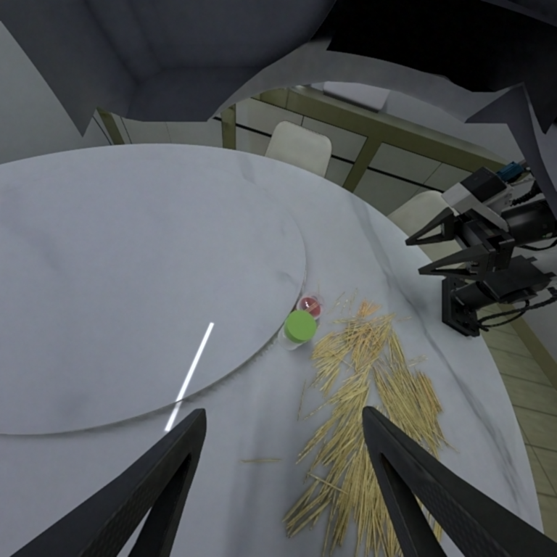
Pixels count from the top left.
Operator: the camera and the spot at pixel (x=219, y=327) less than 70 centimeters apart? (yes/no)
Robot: yes
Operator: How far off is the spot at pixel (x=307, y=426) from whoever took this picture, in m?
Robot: ~0.257 meters
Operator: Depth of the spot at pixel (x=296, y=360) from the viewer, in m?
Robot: ~0.307 meters
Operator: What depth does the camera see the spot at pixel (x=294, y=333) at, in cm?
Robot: ~25.0 centimeters
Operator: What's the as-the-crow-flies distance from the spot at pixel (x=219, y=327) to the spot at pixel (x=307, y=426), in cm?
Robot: ~21.0 centimeters
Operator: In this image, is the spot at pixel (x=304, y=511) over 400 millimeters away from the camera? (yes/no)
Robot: no
